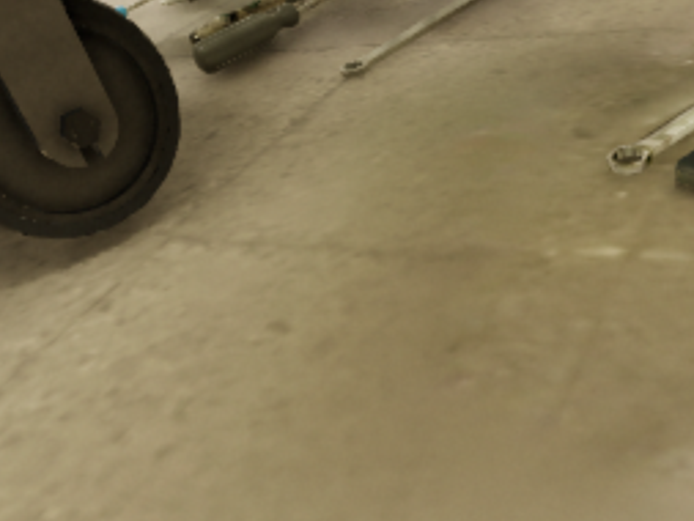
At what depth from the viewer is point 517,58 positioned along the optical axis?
0.610 metres

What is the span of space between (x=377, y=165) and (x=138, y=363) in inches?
7.68

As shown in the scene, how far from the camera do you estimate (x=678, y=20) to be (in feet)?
1.928

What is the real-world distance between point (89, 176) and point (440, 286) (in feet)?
0.762

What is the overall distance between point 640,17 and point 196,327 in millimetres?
411

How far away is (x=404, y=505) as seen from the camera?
28.9 cm

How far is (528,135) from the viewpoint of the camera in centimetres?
50.1

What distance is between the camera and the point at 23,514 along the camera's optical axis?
0.347 m

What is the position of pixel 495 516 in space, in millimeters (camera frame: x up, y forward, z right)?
(-87, 272, 50)

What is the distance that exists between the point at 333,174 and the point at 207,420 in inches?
8.50

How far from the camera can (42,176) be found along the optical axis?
49.5 cm

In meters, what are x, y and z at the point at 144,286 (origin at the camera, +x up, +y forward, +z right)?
(-0.015, 0.478, -0.110)

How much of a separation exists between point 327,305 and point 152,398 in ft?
0.298

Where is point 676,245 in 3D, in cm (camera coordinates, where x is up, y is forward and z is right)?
(0.7, 36.7, 15.2)

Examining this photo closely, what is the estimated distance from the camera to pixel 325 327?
1.294 feet

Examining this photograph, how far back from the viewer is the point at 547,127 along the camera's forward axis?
503 mm

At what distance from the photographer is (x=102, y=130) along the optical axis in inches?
19.10
